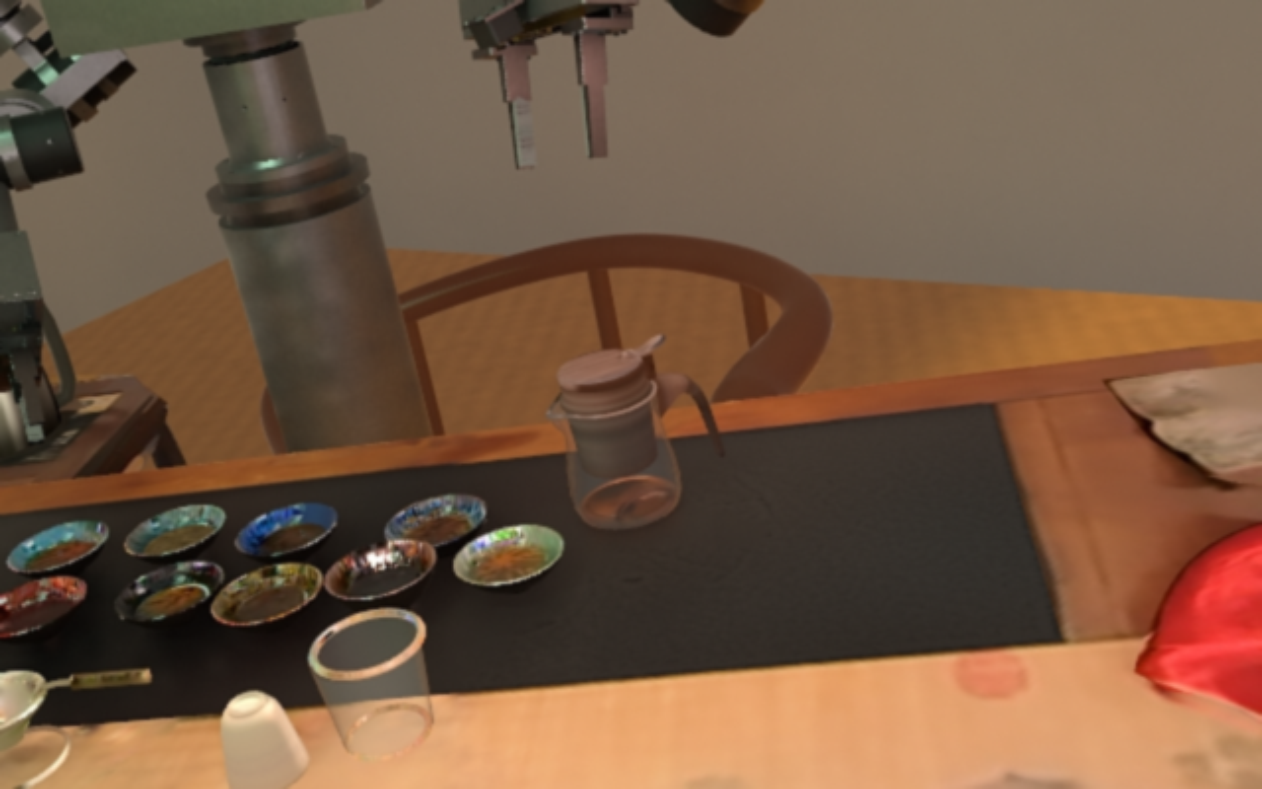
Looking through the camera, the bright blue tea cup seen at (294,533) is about 47.2 inches away.
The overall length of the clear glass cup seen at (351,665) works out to 3.8 inches.
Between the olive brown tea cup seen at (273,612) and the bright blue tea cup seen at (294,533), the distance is 4.9 inches.
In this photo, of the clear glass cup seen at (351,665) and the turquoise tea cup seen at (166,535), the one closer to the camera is the clear glass cup.
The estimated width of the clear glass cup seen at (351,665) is 2.7 inches.
